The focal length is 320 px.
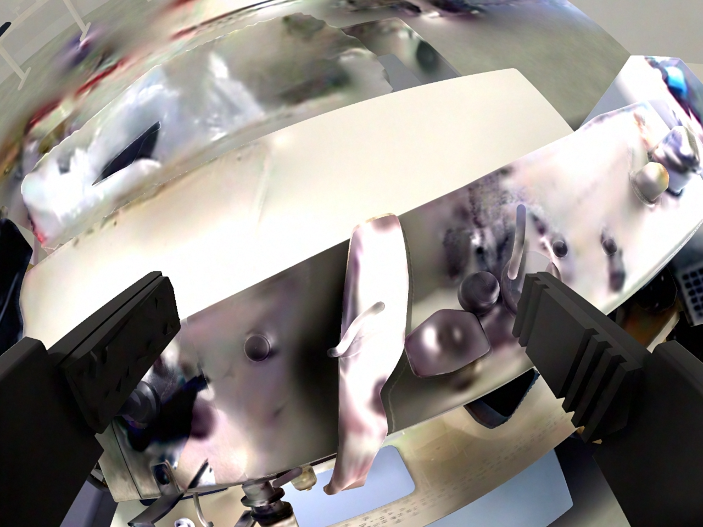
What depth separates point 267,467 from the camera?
10.6 centimetres

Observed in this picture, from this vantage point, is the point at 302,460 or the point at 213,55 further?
the point at 213,55

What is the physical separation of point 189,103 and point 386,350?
2.272 feet

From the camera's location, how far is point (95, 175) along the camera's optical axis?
528 mm

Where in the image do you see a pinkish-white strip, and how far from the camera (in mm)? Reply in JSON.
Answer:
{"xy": [362, 382], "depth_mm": 108}

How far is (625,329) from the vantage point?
0.344 metres

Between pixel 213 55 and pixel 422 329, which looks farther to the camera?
pixel 213 55

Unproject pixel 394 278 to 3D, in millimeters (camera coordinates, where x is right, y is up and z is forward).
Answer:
(16, -6, 122)

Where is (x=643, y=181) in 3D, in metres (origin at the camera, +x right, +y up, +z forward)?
(0.182, 0.051, 0.138)

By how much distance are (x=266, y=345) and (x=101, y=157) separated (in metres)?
0.721

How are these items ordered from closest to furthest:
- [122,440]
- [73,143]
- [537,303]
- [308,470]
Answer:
[537,303]
[122,440]
[308,470]
[73,143]

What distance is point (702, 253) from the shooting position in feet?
0.962

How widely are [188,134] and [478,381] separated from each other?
0.636 meters

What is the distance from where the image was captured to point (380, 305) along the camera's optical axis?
0.316 feet

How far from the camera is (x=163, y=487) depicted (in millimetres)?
99

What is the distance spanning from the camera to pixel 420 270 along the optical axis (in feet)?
0.425

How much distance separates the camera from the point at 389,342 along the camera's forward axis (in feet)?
0.372

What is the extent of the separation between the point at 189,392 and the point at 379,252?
9.7 centimetres
